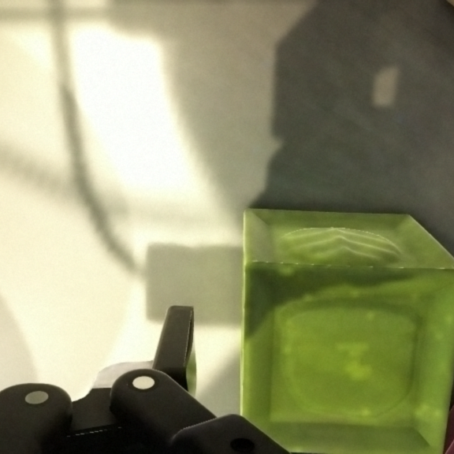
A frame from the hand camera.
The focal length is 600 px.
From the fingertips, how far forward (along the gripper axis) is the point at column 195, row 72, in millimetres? 36 mm.
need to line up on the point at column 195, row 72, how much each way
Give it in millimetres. Left 41 mm; up 68 mm.
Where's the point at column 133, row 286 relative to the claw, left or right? Left.
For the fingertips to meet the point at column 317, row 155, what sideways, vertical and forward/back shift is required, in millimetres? Left 2 mm; up 42 mm; forward 35 mm.
